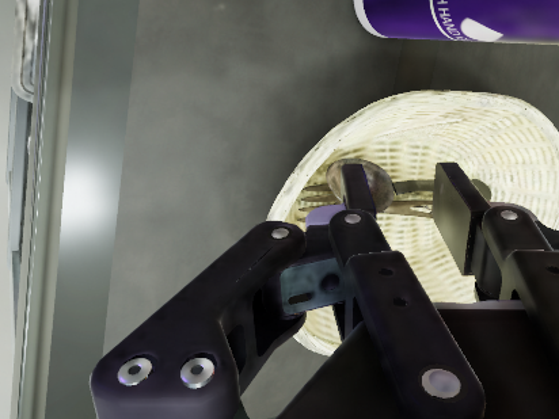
Measured from the camera, the closer of pixel (272, 191) and pixel (392, 380) is pixel (392, 380).
The actual distance between pixel (512, 391) and pixel (392, 380) is close to 19 millimeters.
The Euclidean distance from pixel (272, 191) to pixel (186, 240) measures 55 millimeters.
